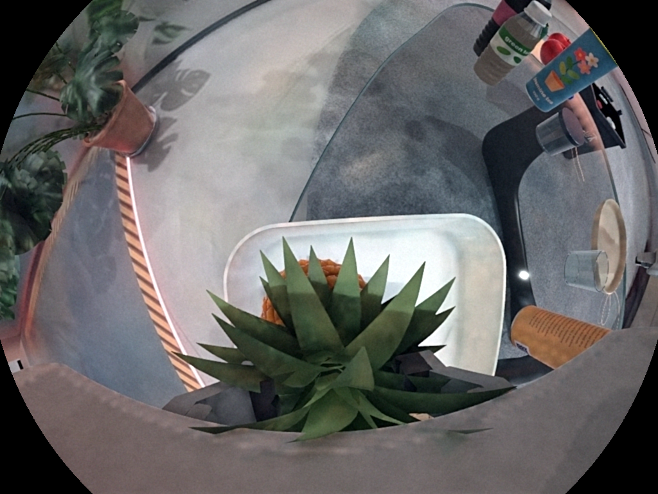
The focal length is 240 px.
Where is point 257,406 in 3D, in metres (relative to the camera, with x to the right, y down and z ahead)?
(-0.024, 0.053, 0.064)

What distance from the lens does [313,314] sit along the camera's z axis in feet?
0.213

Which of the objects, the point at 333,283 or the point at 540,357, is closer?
the point at 333,283

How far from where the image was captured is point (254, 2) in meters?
0.616

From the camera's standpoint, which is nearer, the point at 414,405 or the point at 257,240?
the point at 414,405

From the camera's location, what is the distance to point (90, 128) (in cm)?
40.5

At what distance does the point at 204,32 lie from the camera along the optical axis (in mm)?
632

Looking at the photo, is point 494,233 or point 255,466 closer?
point 255,466

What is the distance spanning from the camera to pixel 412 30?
631mm

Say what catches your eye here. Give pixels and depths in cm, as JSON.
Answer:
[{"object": "potted plant", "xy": [116, 126], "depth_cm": 47.6}, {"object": "clear jar", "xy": [550, 134], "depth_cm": 21.1}, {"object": "pineapple", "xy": [322, 334], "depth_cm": 7.0}, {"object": "blue tea caddy", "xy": [539, 91], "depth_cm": 21.5}, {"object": "empty glass", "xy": [586, 274], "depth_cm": 19.0}]

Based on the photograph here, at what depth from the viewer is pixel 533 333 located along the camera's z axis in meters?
0.201

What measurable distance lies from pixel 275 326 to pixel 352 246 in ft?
0.166

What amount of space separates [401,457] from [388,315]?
0.032 metres

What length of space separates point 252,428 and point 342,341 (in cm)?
5.6

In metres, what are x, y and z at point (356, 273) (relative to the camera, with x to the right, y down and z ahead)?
(0.009, 0.008, 0.072)

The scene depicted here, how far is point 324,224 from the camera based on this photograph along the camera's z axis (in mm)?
178

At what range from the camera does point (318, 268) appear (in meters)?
0.100

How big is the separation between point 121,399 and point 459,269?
29.1 cm
